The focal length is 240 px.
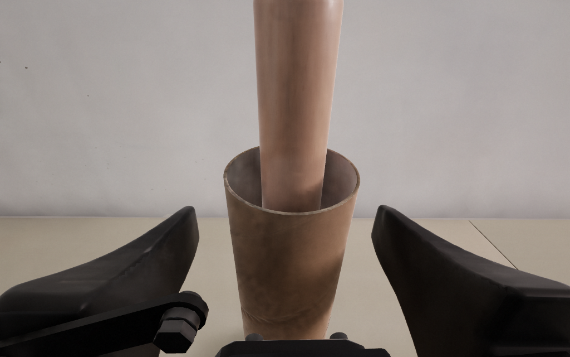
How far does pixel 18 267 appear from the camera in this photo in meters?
0.37

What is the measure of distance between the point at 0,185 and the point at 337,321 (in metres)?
0.60

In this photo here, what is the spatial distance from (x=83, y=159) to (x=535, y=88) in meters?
0.70

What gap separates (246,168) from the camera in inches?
4.21

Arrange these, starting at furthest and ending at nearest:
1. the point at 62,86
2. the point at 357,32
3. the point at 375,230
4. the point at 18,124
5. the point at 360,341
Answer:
the point at 18,124 → the point at 62,86 → the point at 357,32 → the point at 360,341 → the point at 375,230

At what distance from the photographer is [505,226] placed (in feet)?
1.49

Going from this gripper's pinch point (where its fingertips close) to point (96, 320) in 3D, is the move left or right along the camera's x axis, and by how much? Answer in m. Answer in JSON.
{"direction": "left", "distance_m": 0.037}

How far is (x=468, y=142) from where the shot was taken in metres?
0.39

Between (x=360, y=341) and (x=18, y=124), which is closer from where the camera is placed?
(x=360, y=341)

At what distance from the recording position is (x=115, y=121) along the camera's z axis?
1.214 feet

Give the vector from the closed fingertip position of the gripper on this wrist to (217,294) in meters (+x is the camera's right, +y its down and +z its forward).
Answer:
(-0.093, 0.136, 0.209)

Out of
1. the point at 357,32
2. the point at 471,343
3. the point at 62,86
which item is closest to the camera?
the point at 471,343

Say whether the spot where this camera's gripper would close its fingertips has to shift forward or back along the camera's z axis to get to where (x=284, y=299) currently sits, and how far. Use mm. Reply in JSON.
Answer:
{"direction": "back", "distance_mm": 33}

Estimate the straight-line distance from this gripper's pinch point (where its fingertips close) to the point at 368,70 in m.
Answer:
0.29

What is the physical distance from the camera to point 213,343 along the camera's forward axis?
28.3cm

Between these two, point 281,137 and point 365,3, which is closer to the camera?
point 281,137

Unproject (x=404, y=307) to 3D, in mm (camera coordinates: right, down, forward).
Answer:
(48, 52, 98)

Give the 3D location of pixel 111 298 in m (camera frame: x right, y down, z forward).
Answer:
(-0.044, 0.031, 0.062)

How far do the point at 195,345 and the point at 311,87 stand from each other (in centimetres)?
32.3

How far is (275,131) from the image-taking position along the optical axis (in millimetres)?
78

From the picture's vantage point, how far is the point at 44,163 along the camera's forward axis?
0.41m

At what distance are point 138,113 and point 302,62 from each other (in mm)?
379

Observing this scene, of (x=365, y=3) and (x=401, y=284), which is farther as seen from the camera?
(x=365, y=3)

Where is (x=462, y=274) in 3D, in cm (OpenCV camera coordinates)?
(5.0, 2.7, 6.8)

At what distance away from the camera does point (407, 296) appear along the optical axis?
96 millimetres

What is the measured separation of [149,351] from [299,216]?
0.07 metres

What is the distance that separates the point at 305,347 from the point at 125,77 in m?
0.41
